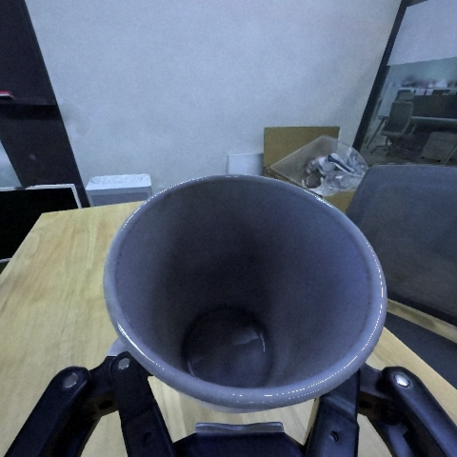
### Do you know how wide the mug @ [256, 288] is?
1: 8 cm 2: 4 cm 3: 2 cm
1

### Estimate how far from the lens the mug @ [256, 288] is.
1: 15 cm 2: 9 cm 3: 6 cm
1

